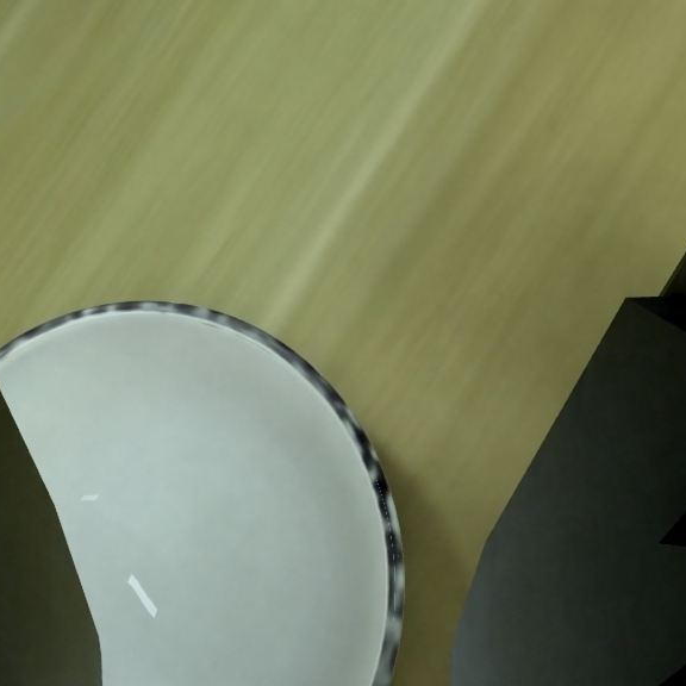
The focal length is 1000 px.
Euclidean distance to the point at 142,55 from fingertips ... 23.7cm
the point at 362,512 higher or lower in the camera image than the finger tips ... higher
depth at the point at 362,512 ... 20.8cm
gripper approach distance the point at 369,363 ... 16.0cm
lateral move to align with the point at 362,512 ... 2.1cm right
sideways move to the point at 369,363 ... 2.8cm right
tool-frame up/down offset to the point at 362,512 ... 2.3cm down
